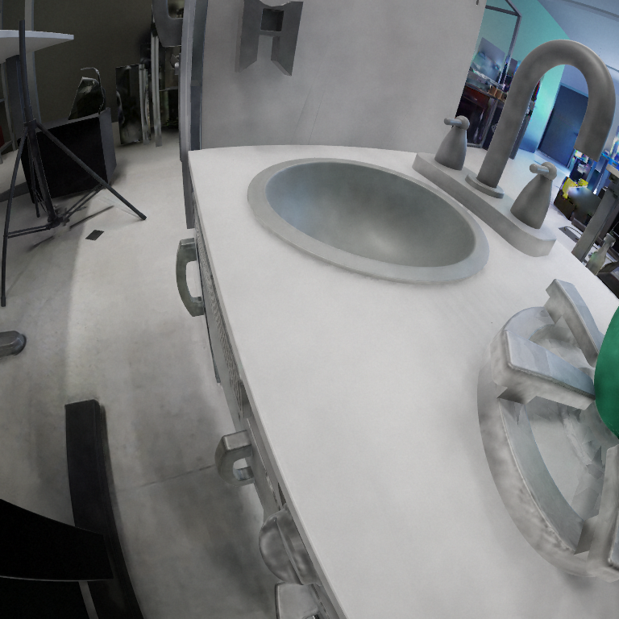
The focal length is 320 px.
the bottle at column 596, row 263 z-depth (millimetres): 1091
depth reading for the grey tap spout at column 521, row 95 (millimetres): 163
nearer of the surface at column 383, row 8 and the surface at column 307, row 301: surface at column 307, row 301
